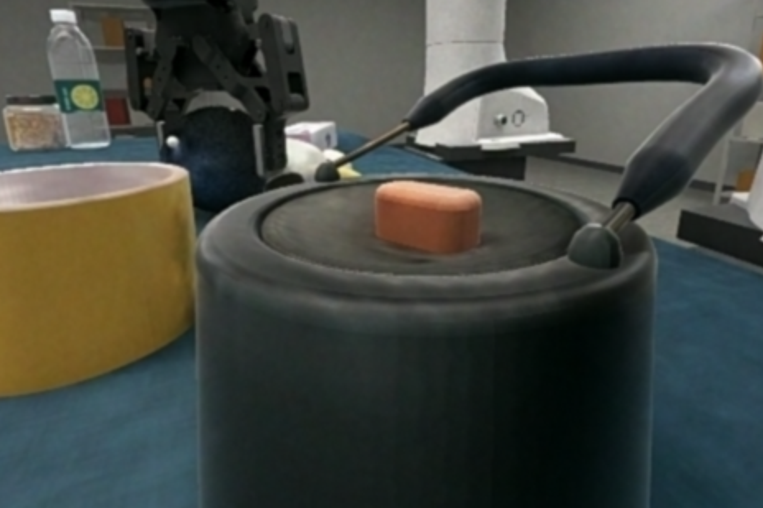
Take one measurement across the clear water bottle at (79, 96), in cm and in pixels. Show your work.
True size ≈ 19.9 cm
Endpoints: (64, 21), (89, 147)
Size in pixels = sqrt((89 - 64)^2 + (147 - 21)^2) = 128 px
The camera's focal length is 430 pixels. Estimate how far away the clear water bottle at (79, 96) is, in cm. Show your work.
Distance from the camera = focal length * true size / size in pixels = 430 * 19.9 / 128 = 66.9 cm
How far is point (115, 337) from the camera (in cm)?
14.4
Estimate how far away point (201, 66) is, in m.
0.292
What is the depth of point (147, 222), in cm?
14.8
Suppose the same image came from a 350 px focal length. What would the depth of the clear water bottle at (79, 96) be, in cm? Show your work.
Distance from the camera = focal length * true size / size in pixels = 350 * 19.9 / 128 = 54.4 cm
